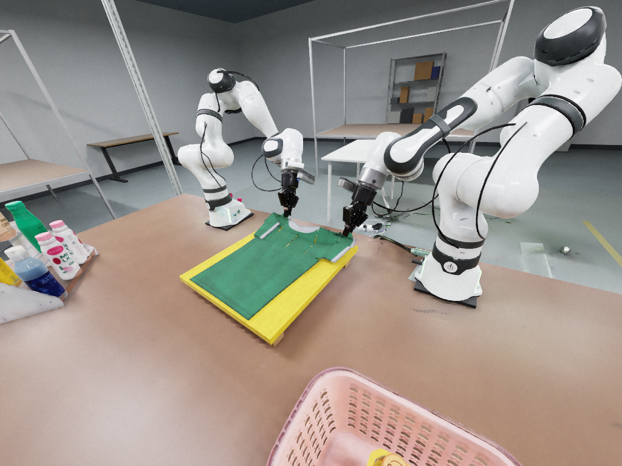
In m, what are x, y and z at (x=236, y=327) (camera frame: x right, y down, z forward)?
(-0.215, 0.274, 0.682)

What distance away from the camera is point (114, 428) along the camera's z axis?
489 mm

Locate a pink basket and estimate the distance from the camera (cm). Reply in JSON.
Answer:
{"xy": [337, 453], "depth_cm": 42.7}

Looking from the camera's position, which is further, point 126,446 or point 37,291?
point 37,291

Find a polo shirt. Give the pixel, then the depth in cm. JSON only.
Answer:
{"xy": [257, 269], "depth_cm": 78.5}

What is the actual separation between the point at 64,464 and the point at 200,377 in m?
0.250

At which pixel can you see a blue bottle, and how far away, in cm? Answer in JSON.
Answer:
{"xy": [31, 266], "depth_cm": 74.0}

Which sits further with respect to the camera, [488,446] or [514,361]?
[514,361]

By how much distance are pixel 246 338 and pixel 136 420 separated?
26.5 centimetres

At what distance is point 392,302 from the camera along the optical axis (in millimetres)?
723

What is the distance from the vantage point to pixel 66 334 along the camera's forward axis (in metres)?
0.704

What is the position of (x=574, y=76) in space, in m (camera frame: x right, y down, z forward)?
(0.536, -0.318, 0.481)

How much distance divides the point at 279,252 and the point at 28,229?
0.954 metres

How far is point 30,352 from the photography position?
0.658 meters

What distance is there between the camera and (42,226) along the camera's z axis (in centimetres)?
92.7

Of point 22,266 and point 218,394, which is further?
point 22,266

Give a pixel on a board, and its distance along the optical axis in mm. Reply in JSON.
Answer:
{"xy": [292, 303], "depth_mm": 651}

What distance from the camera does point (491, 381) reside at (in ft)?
1.691

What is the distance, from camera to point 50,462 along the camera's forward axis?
44.8 cm

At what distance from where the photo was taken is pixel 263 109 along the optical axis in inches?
41.34

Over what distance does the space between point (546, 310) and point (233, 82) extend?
1381 mm

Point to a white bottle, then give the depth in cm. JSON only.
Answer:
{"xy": [51, 249], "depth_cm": 85.7}
